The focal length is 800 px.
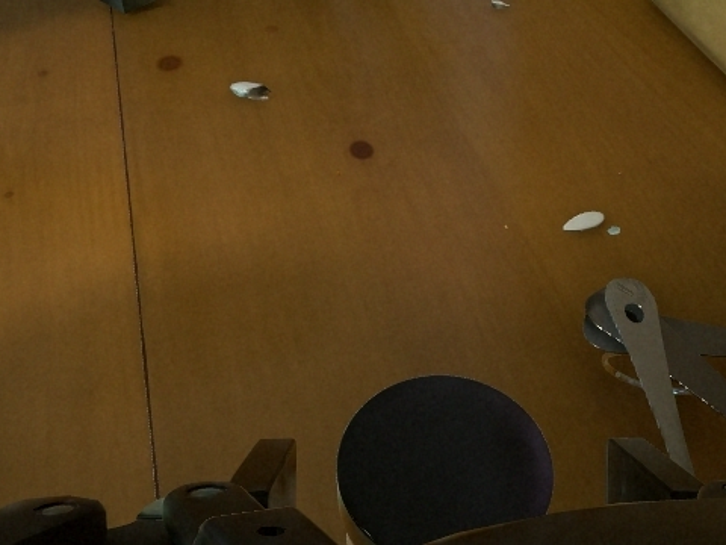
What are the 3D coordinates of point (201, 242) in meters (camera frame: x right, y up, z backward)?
(-0.066, 0.012, -0.332)

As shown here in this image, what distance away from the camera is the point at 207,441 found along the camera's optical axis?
0.267 meters

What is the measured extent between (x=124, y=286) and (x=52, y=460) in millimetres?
77

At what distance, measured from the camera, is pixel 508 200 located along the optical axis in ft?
1.139

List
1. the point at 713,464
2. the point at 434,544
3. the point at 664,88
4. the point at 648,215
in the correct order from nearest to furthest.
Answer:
the point at 434,544 → the point at 713,464 → the point at 648,215 → the point at 664,88

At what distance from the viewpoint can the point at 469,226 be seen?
336 millimetres

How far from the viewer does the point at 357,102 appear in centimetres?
40.0

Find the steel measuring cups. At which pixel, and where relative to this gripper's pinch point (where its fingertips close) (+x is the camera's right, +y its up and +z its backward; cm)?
(636, 326), offset (6.8, 2.6, -8.8)

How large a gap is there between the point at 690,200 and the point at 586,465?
5.81 inches

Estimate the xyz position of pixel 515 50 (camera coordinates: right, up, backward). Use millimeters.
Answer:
(83, 121, -431)

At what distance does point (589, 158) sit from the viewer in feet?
1.204

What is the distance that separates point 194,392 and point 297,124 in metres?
0.158

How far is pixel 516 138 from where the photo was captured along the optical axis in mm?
378

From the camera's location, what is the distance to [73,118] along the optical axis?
393mm

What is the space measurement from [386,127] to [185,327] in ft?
0.478

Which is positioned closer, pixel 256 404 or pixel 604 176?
pixel 256 404

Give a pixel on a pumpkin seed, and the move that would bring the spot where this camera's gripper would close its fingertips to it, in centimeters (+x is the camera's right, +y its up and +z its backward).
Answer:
(596, 218), offset (8.2, 6.5, -17.5)

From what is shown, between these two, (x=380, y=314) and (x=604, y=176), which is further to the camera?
(x=604, y=176)

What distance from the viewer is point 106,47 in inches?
17.21
